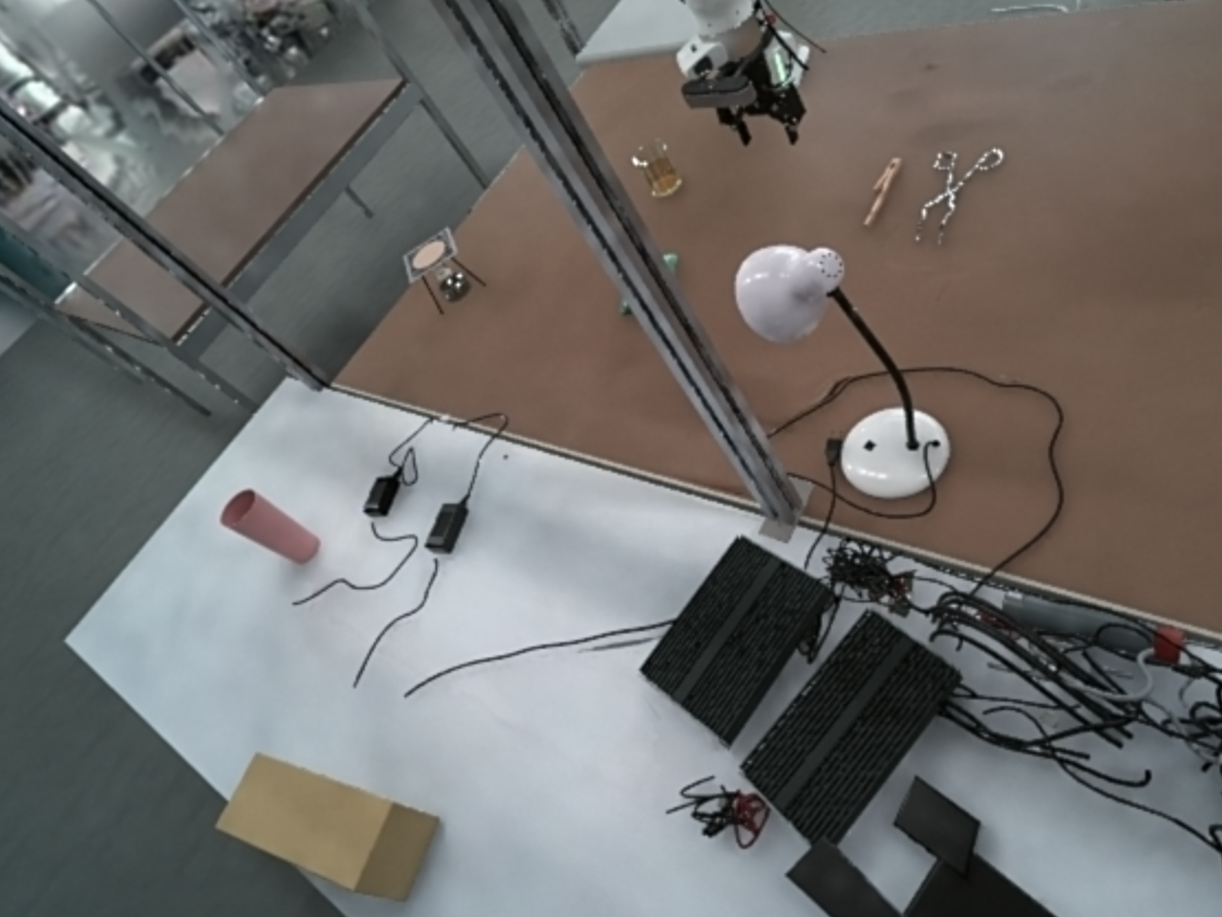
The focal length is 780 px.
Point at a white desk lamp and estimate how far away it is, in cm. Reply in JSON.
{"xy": [805, 284], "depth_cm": 87.8}
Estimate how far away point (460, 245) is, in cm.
194.1
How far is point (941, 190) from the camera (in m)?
1.372
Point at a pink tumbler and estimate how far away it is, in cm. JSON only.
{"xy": [291, 533], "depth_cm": 141.4}
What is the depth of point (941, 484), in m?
1.038
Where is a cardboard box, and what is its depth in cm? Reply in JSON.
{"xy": [379, 854], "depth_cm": 95.1}
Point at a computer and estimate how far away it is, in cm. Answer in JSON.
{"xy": [757, 594], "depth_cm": 99.8}
